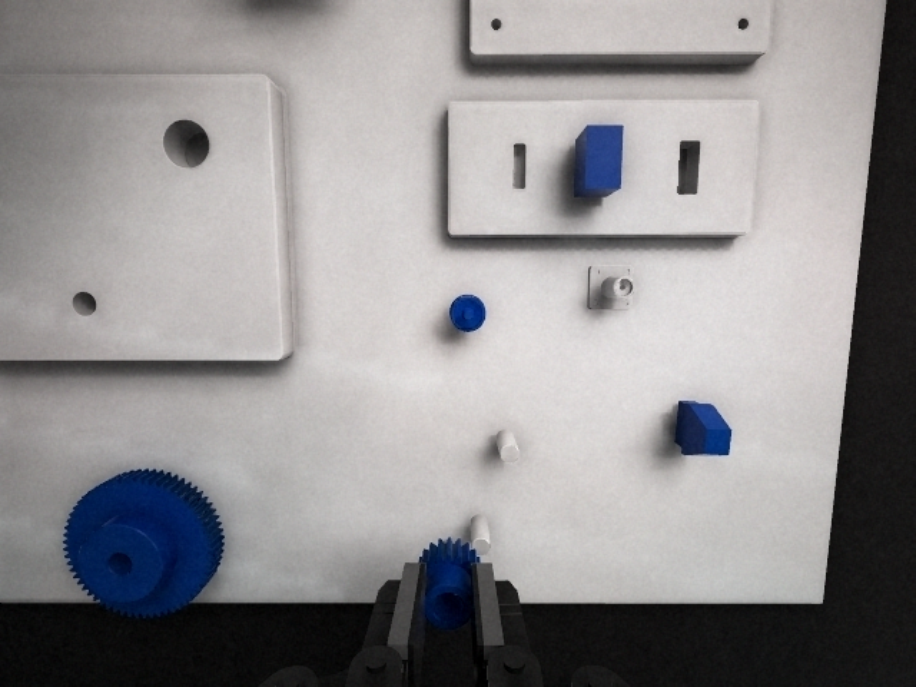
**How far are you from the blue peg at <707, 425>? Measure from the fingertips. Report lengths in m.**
0.112 m.

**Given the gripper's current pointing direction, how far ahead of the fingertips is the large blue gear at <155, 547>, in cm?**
3.8 cm.

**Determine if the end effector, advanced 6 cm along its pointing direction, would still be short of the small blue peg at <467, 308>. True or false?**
False.

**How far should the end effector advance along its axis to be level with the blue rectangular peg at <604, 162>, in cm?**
3.3 cm.

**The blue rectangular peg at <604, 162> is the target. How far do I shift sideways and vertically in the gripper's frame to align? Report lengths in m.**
0.054 m right / 0.141 m up.

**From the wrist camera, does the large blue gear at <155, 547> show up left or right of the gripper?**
Left.

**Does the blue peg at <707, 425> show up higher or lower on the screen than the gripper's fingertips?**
Higher.

